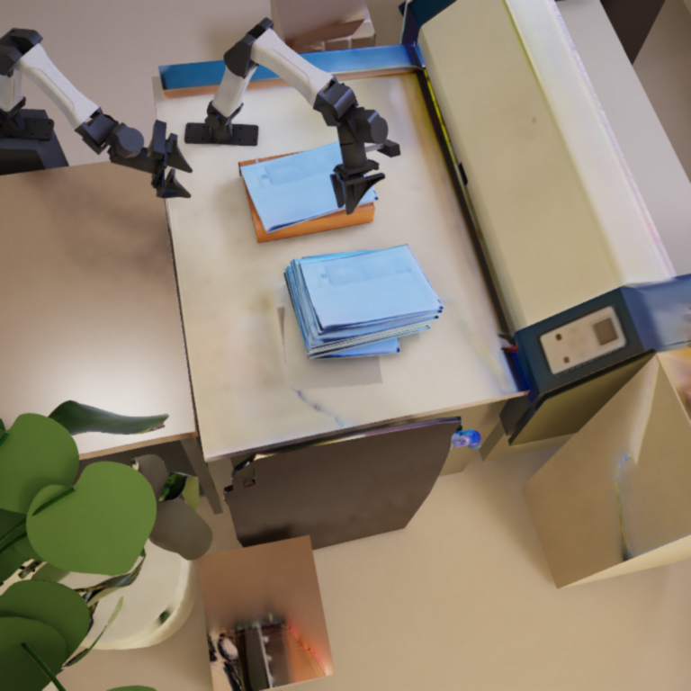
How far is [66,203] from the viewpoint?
1.947 m

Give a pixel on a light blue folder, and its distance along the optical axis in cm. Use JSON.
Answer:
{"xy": [351, 288], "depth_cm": 176.4}

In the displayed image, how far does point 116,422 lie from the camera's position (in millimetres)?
1354

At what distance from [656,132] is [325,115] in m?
0.971

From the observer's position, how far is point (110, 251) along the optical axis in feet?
6.215

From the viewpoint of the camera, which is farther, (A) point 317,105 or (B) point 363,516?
(B) point 363,516

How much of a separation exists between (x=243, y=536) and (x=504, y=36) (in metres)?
1.518

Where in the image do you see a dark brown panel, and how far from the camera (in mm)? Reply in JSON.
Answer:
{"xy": [338, 474], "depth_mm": 1706}

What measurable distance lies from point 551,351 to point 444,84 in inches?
33.72

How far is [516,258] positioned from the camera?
73.36 inches

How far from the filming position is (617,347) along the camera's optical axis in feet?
5.423

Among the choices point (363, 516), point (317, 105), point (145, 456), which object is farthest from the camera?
point (363, 516)

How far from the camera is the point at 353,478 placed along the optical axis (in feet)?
5.775

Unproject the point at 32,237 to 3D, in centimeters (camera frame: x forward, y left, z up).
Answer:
(189.9, 78.9, 27.1)

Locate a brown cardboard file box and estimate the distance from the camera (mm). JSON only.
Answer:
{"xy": [297, 229], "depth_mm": 1918}

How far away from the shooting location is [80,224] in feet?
6.310

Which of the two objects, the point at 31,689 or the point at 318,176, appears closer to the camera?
the point at 31,689

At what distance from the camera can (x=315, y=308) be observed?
1.715m

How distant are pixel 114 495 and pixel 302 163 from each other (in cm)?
111.8

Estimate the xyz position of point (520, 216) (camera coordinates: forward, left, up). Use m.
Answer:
(1.881, -0.438, 0.323)

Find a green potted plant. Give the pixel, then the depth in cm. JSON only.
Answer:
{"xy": [111, 530], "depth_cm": 113.2}
